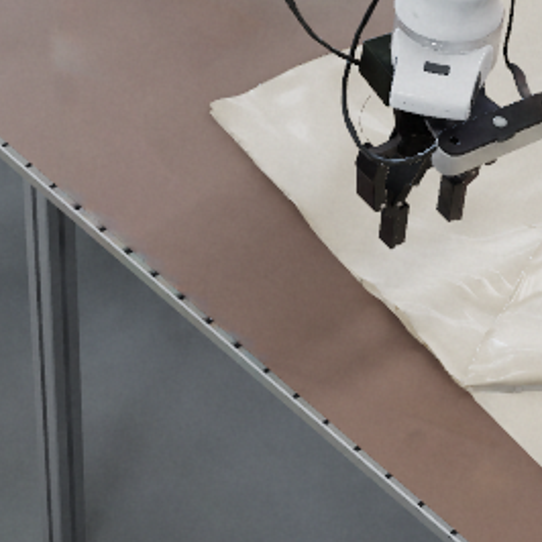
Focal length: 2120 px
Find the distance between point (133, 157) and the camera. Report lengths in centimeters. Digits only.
205
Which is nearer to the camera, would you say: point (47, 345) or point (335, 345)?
point (335, 345)
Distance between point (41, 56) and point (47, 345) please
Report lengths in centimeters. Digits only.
38
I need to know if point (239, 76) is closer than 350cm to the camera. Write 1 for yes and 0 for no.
1
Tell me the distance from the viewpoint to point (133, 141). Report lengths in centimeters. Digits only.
207
